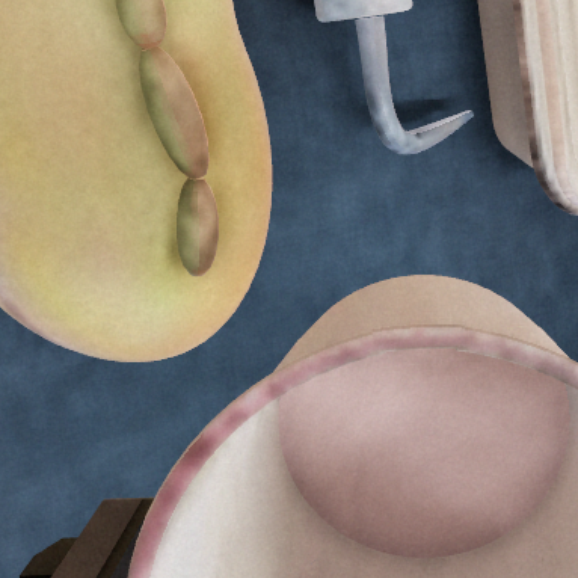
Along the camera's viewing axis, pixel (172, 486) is 5.0 inches out.
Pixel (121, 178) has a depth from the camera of 10.6 inches.
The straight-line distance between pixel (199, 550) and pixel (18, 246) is 5.5 inches.
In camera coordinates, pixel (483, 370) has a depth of 8.0 inches.
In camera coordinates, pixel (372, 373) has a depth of 8.0 inches.
